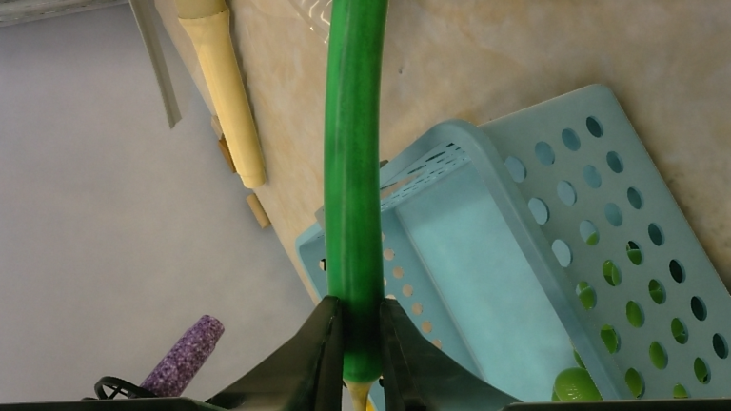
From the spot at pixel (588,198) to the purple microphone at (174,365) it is forty-two centimetres.
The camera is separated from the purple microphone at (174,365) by forty-five centimetres.
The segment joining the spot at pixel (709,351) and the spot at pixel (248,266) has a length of fifty-seven centimetres.
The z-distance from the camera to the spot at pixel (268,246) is sixty-seven centimetres.
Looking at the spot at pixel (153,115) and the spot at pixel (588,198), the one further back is the spot at pixel (153,115).
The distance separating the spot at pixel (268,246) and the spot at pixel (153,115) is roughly twenty-five centimetres.
